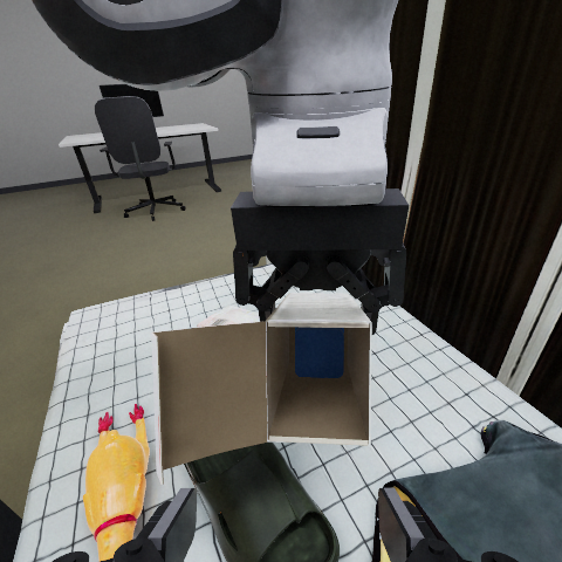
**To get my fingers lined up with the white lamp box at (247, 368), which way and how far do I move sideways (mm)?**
32 left

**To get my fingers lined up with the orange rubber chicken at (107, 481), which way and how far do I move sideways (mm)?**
211 left

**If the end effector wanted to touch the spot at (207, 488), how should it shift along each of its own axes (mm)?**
95 left, then 106 down, then 227 forward

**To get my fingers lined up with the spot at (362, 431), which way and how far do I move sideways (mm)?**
61 right

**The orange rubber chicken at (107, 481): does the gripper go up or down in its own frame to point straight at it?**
down

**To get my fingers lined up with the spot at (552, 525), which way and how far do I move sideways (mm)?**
290 right

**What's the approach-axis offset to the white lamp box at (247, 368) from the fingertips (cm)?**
8.6

